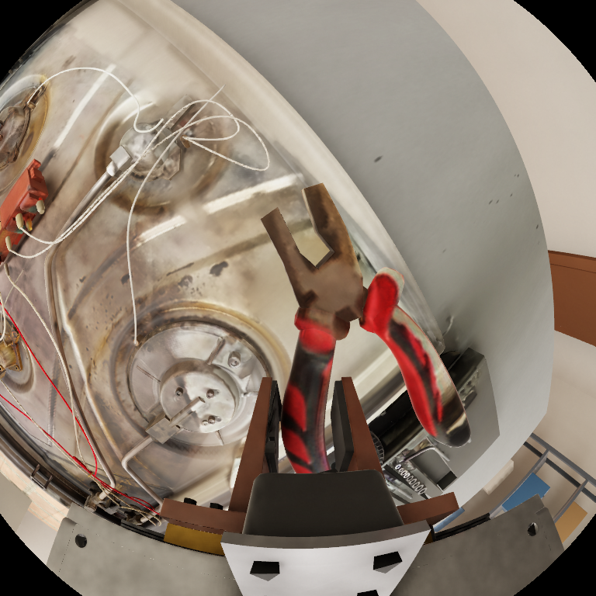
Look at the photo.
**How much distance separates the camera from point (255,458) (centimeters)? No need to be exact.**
approximately 7 cm

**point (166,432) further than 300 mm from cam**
no

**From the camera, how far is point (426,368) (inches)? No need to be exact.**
approximately 4 in

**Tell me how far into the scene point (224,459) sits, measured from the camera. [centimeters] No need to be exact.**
approximately 21 cm

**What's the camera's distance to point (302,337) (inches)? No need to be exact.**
approximately 4 in

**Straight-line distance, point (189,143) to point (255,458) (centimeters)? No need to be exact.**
approximately 19 cm

